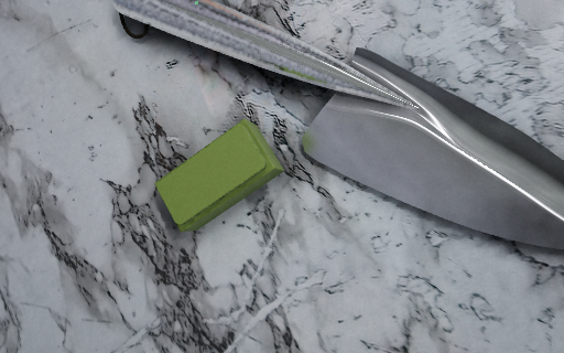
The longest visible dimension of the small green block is 64 mm.
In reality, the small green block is 36 mm wide.
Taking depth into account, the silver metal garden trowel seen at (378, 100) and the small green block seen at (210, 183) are 96 mm apart.
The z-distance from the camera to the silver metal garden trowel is 225 mm.
